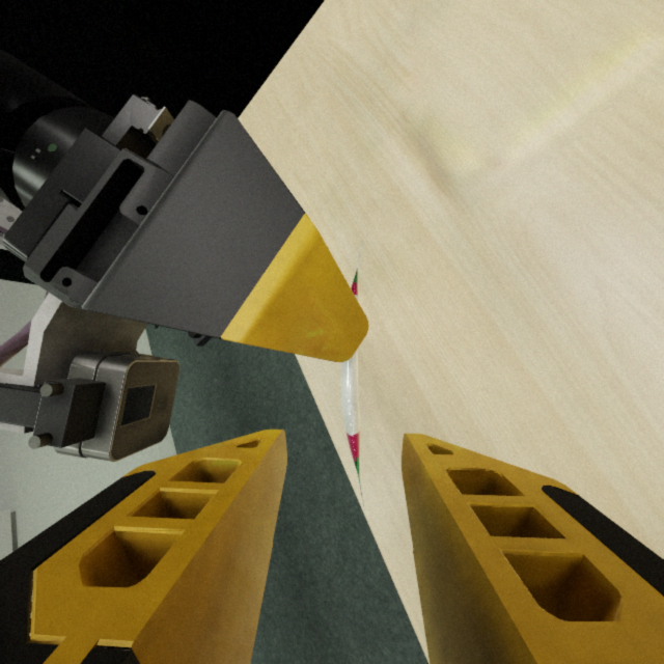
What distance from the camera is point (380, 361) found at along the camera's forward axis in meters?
0.303

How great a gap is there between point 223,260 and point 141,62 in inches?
53.01

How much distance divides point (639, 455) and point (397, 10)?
445 millimetres

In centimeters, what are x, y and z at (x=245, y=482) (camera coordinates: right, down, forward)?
(-1.7, 2.9, 6.1)

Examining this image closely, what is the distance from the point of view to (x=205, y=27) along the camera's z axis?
0.982 meters

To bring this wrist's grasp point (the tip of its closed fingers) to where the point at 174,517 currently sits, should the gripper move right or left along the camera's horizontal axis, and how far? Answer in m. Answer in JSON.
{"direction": "left", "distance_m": 0.034}

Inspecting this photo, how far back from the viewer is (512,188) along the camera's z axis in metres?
0.253

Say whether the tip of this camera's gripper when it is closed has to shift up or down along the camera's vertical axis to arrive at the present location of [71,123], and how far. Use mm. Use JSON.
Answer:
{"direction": "up", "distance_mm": 111}

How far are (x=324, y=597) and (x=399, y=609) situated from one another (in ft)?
0.904

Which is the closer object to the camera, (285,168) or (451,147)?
(451,147)

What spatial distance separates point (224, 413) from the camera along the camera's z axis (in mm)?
1405

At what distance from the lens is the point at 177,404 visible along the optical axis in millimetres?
1601

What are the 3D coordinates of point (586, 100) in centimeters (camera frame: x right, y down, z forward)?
(18.7, -17.0, 23.1)

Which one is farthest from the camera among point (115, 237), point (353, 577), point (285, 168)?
point (353, 577)

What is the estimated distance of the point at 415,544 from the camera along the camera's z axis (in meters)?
0.077

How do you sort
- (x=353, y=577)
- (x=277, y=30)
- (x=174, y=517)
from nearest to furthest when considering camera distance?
(x=174, y=517), (x=353, y=577), (x=277, y=30)

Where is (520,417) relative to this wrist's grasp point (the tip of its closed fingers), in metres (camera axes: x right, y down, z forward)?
(0.139, 0.031, 0.145)

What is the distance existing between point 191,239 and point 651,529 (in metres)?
0.298

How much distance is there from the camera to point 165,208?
0.075 m

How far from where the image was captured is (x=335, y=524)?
1.059 m

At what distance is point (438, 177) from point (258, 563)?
0.310 metres

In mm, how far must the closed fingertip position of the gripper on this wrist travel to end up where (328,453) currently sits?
1078

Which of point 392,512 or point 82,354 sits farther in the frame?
point 392,512

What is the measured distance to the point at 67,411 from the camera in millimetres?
107

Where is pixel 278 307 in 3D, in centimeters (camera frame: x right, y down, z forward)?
(-1.3, -0.6, 7.6)

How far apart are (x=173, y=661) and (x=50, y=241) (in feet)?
0.305

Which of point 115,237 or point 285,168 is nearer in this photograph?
point 115,237
